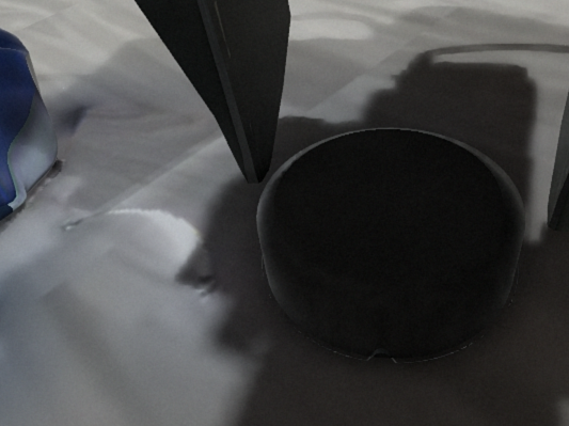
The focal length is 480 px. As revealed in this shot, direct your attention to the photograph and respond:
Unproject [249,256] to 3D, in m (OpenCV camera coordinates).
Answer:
(-0.014, 0.017, 0.179)

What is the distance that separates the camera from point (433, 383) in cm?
13.7

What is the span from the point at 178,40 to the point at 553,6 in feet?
0.797

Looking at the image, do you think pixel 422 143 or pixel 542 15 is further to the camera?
pixel 542 15

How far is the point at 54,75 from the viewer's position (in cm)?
31.8

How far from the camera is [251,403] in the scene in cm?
14.0

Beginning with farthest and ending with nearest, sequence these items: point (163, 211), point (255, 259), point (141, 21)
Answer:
point (141, 21) → point (163, 211) → point (255, 259)

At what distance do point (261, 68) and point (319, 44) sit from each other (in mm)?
152

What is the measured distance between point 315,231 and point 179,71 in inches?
7.51

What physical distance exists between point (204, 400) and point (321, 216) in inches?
2.61

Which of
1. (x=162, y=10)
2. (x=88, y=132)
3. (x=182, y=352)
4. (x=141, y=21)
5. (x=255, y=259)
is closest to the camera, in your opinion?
(x=162, y=10)

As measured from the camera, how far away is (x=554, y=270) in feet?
0.519

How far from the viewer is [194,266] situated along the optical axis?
0.179 metres

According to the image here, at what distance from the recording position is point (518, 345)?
142 millimetres

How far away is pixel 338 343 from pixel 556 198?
7.1 centimetres

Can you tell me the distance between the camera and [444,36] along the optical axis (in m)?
0.274

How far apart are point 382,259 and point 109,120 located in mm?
193

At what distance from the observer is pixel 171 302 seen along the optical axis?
0.554 feet

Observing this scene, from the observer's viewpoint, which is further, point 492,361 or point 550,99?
point 550,99

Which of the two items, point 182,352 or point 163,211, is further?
point 163,211

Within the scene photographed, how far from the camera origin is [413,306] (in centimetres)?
12.8

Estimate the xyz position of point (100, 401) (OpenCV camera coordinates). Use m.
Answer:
(-0.057, 0.059, 0.145)

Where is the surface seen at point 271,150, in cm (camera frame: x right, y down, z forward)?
(-0.5, -2.2, 17.0)
